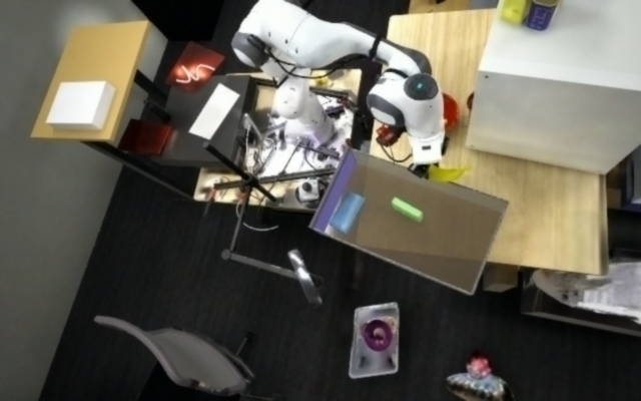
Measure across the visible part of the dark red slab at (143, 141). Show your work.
True size ~ 15.8 cm
Opposite edges: (141, 153), (148, 121)
Size in the image = sqrt((148 - 141)**2 + (153 - 121)**2) = 33 px
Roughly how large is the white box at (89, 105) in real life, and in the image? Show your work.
True size ~ 25.7 cm
Opposite edges: (53, 104), (110, 106)
Size in the image = sqrt((110 - 53)**2 + (106 - 104)**2) = 57 px
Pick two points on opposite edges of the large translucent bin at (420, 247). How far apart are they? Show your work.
True size ~ 52.3 cm
Opposite edges: (329, 184), (490, 249)
Size in the image = sqrt((490 - 329)**2 + (249 - 184)**2) = 174 px
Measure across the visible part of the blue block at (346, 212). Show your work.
True size ~ 13.2 cm
Opposite edges: (337, 229), (357, 195)
Size in the image = sqrt((357 - 337)**2 + (229 - 195)**2) = 39 px
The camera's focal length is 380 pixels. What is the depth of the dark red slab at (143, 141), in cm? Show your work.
Distance = focal length * true size / size in the image = 380 * 15.8 / 33 = 181.9 cm
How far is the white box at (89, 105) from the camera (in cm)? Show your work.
Distance = focal length * true size / size in the image = 380 * 25.7 / 57 = 171.3 cm
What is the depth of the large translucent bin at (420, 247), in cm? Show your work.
Distance = focal length * true size / size in the image = 380 * 52.3 / 174 = 114.2 cm
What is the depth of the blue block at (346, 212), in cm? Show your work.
Distance = focal length * true size / size in the image = 380 * 13.2 / 39 = 128.6 cm
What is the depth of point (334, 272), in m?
2.28
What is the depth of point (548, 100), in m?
0.87
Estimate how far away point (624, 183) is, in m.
1.35
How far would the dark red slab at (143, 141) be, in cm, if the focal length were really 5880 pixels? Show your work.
Distance = focal length * true size / size in the image = 5880 * 15.8 / 33 = 2815.3 cm
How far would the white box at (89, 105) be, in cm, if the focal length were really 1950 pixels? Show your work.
Distance = focal length * true size / size in the image = 1950 * 25.7 / 57 = 879.2 cm
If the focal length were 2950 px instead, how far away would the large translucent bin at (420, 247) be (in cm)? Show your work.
Distance = focal length * true size / size in the image = 2950 * 52.3 / 174 = 886.7 cm
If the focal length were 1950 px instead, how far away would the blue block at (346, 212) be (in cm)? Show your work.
Distance = focal length * true size / size in the image = 1950 * 13.2 / 39 = 660.0 cm
